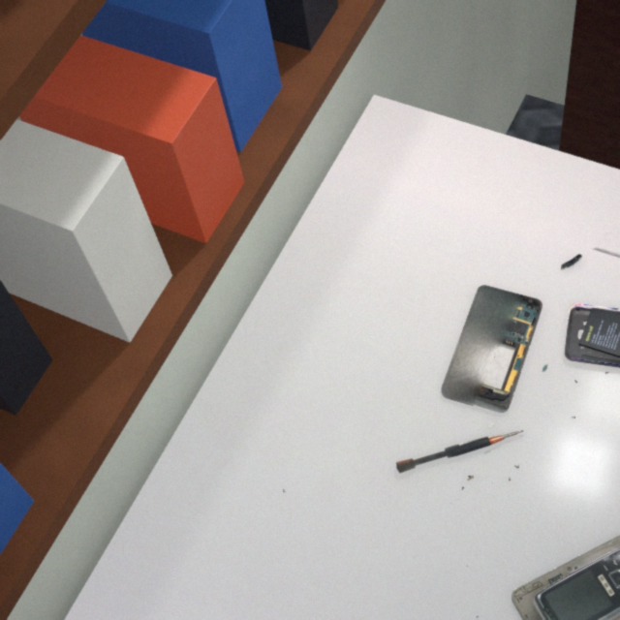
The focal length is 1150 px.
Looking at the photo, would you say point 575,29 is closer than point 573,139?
Yes

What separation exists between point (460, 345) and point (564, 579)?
0.29 meters

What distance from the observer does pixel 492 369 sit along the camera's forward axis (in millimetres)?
1263

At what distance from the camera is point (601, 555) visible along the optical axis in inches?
44.99

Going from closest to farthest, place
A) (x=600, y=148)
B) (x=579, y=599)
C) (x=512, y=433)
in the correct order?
(x=579, y=599), (x=512, y=433), (x=600, y=148)

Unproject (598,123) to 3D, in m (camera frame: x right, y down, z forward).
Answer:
(0.477, -0.309, 1.897)

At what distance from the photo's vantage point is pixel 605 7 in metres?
1.68

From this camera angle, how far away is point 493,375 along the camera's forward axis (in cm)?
126.0

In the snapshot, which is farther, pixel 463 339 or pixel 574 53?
pixel 574 53

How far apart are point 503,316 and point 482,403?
11.2cm

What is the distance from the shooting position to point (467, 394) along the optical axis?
4.106ft

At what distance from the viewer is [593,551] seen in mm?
1146

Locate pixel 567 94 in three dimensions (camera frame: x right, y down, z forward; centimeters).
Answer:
(42.1, -35.3, 187.4)

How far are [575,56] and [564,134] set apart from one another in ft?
0.63

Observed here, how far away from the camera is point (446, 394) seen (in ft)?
4.11

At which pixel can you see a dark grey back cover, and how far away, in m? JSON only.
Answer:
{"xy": [573, 327], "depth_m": 1.278}

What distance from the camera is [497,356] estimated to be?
4.168 ft

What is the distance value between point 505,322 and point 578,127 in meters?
0.75
